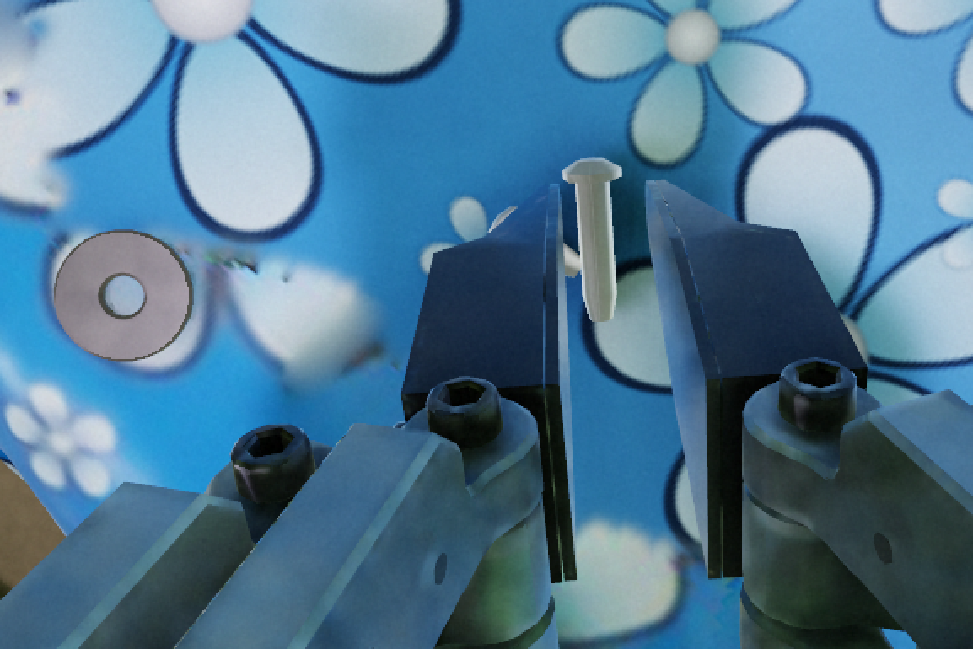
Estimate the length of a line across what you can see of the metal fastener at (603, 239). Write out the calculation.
Physical size ≈ 2.2 cm
Opposite edges: (589, 158), (614, 304)
Apparent size = √((614 − 589)² + (304 − 158)²) = 148 px
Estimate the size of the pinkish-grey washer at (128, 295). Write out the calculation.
Physical size ≈ 1.9 cm
Opposite edges: (53, 295), (193, 295)
Apparent size = 193 − 53 = 140 px
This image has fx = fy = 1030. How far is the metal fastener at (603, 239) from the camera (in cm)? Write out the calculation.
Distance = focal length × physical size / apparent size = 1030 × 2.2 / 148 = 15.3 cm
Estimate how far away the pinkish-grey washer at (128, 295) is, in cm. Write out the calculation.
Distance = focal length × physical size / apparent size = 1030 × 1.9 / 140 = 14.0 cm
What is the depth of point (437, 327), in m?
0.089
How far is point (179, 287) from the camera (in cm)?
14.6
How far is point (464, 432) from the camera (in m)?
0.070
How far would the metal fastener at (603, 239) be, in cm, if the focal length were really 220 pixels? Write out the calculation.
Distance = focal length × physical size / apparent size = 220 × 2.2 / 148 = 3.3 cm
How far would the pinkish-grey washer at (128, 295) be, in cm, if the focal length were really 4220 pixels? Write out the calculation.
Distance = focal length × physical size / apparent size = 4220 × 1.9 / 140 = 57.3 cm
